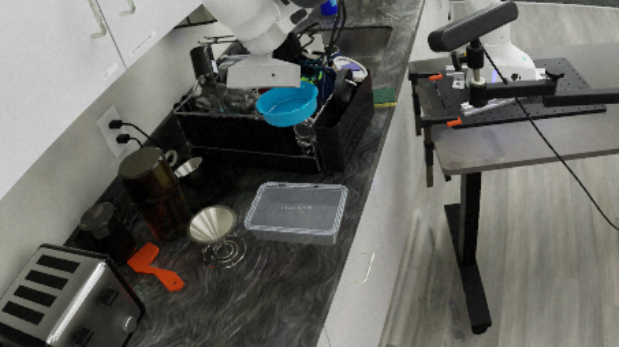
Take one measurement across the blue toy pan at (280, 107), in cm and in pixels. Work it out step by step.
Physical span ≈ 10.5 cm
Edge pixels: (262, 113), (316, 94)
Apparent span = √((316 − 262)² + (113 − 94)²) = 57 px
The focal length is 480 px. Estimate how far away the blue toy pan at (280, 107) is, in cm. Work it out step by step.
Distance = focal length × physical span / apparent span = 480 × 10.5 / 57 = 88.4 cm
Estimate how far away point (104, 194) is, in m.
1.15
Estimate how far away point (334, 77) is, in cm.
112.5
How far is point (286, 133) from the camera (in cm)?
110.4
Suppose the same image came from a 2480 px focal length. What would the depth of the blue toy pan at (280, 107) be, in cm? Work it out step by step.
Distance = focal length × physical span / apparent span = 2480 × 10.5 / 57 = 456.8 cm
